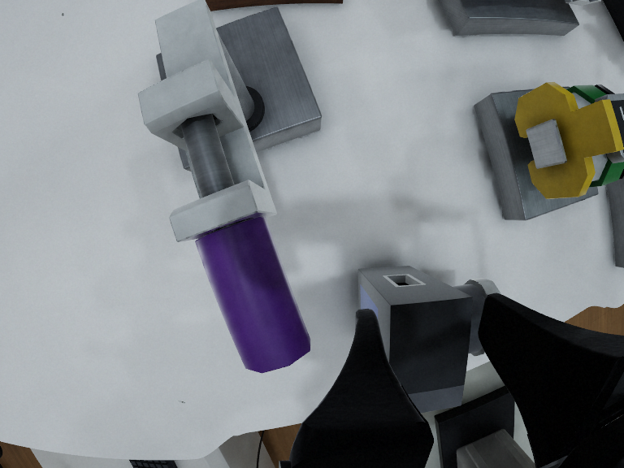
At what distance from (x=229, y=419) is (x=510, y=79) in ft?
1.097

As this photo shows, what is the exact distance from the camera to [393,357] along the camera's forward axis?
11.1cm

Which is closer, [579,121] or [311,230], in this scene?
[579,121]

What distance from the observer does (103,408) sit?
0.204m

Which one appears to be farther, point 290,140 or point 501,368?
point 290,140

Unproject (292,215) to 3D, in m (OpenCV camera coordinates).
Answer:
(-0.012, -0.011, 0.196)

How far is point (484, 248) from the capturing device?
0.644 ft

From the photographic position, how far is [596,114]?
8.8 cm

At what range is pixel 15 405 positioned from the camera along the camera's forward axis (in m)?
0.207

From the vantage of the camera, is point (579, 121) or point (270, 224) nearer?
point (579, 121)

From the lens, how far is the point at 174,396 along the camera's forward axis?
7.97 inches

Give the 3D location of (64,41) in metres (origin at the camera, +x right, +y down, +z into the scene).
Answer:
(-0.226, -0.176, 0.189)

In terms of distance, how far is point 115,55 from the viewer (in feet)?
0.624

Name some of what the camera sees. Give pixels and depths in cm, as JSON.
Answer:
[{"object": "yellow plate", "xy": [541, 103], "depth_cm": 12.1}, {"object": "purple cylinder", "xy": [241, 279], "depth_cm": 6.2}, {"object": "tall stand", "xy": [247, 69], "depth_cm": 16.4}]

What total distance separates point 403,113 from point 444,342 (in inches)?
5.76

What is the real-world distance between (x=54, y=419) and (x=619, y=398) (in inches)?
15.94

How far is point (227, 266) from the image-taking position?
62 mm

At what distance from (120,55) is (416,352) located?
277 mm
